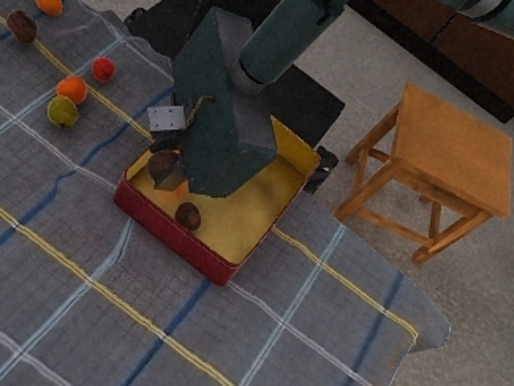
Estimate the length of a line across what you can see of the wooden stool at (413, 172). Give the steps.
True size ~ 45.4 cm
Edges: (357, 142), (492, 216)
Size in pixels = sqrt((492 - 357)**2 + (216 - 142)**2) = 154 px
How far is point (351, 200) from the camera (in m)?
1.447
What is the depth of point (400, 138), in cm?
129.5
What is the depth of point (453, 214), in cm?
172.0
